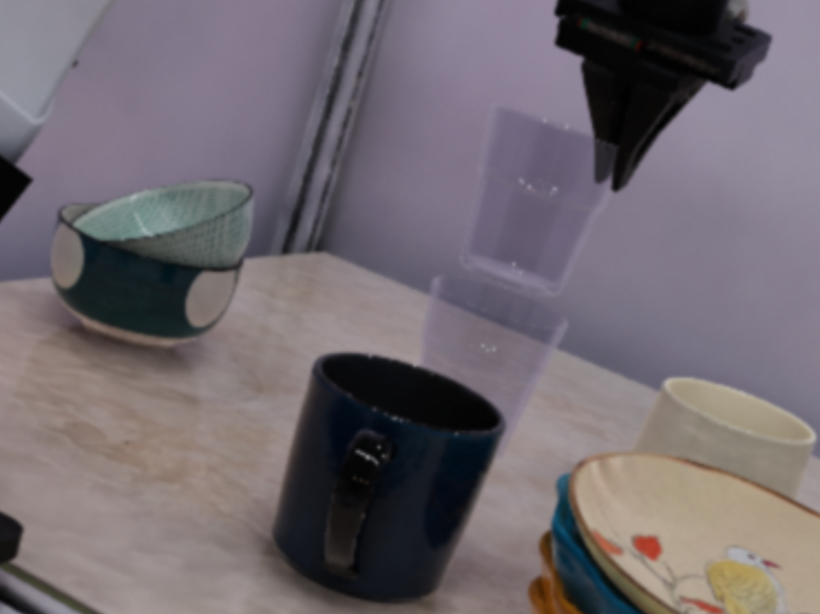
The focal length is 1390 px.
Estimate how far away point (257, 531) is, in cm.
64.5
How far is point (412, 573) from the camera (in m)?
0.606
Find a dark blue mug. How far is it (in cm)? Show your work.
Location: (372, 440)
Opposite edges: (289, 450), (472, 511)
Apparent size = sqrt((472 - 289)^2 + (511 - 450)^2) = 193 px
Physical size ≈ 8.5 cm
Distance = focal length * physical size / apparent size = 1390 * 8.5 / 193 = 61.2 cm
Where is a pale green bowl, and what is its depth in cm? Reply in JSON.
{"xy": [188, 235], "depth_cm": 78.7}
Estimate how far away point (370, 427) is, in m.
0.579
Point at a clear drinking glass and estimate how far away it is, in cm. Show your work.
Location: (553, 191)
Opposite edges: (510, 286), (559, 123)
Apparent size = sqrt((559 - 510)^2 + (286 - 123)^2) = 170 px
Physical size ≈ 9.4 cm
Distance = focal length * physical size / apparent size = 1390 * 9.4 / 170 = 76.9 cm
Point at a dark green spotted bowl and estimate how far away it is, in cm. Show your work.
Location: (164, 308)
Opposite edges: (51, 253), (222, 316)
Apparent size = sqrt((222 - 51)^2 + (316 - 253)^2) = 182 px
Physical size ≈ 10.6 cm
Distance = focal length * physical size / apparent size = 1390 * 10.6 / 182 = 81.0 cm
